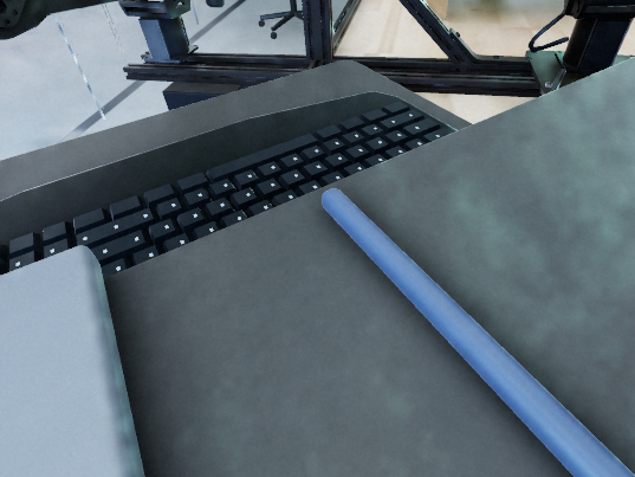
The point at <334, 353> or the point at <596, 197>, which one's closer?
the point at <334, 353>
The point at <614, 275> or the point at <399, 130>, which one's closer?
the point at <614, 275>
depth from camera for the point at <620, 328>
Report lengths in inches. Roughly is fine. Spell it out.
four inches
